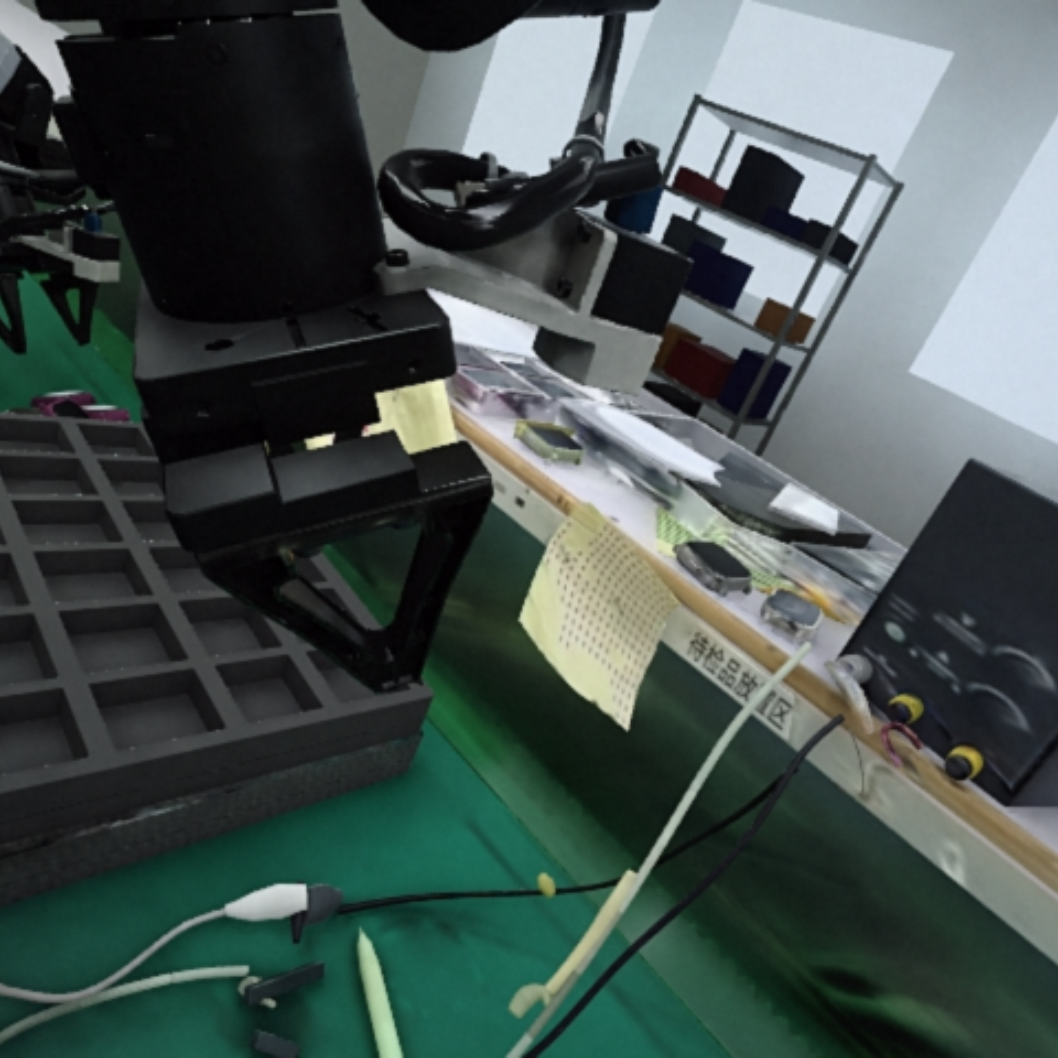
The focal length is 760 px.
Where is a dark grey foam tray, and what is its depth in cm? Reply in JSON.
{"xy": [71, 860], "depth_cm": 41.2}
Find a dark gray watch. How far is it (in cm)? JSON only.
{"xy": [719, 578], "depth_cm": 49.0}
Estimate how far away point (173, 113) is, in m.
0.15
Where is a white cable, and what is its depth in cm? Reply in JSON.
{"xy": [549, 1010], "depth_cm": 37.1}
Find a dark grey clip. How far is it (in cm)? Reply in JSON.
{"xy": [305, 973], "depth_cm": 42.0}
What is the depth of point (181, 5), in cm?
13.7
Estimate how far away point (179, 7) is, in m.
0.14
